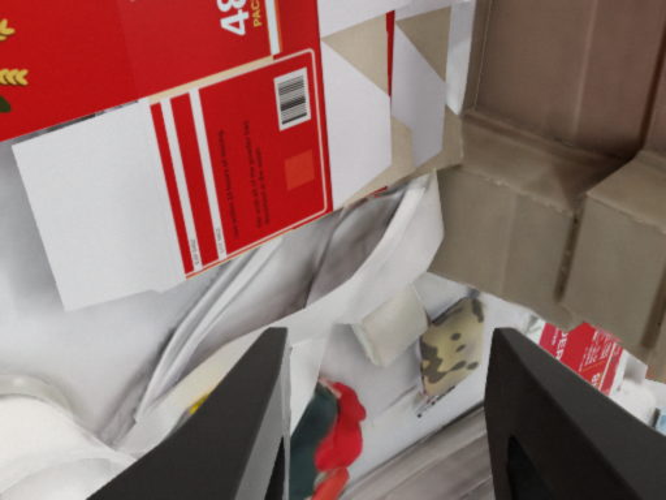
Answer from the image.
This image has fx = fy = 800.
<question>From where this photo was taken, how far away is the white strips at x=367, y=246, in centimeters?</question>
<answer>Roughly 45.0 centimeters.</answer>
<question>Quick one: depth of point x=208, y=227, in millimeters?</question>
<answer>Approximately 359 millimeters.</answer>
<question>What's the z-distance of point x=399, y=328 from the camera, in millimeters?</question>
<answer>512 millimeters.</answer>
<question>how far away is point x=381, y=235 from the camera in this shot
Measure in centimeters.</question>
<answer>45.0 centimeters from the camera.</answer>
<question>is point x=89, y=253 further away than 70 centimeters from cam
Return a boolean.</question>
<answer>false</answer>
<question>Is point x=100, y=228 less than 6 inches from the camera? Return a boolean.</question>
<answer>false</answer>
